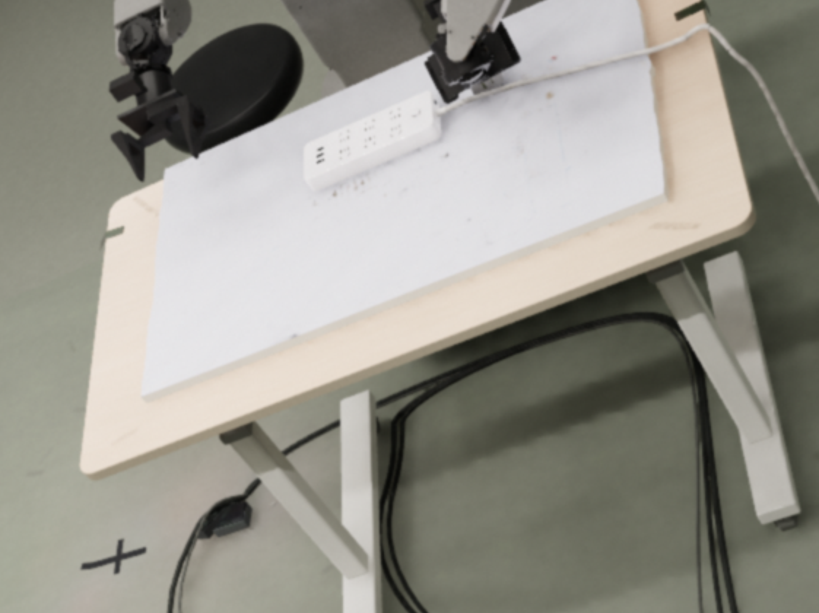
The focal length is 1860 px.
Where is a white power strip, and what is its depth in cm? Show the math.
Pixel: (333, 156)
Edges: (303, 170), (444, 109)
Apparent size = √((444 - 303)² + (170 - 109)²) = 154 px
Actual size ≈ 22.7 cm
Distance from the camera = focal length × actual size / apparent size = 1860 × 22.7 / 154 = 274.2 cm
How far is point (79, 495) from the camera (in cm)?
370.7
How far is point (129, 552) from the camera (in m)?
3.522
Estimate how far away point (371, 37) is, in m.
3.014
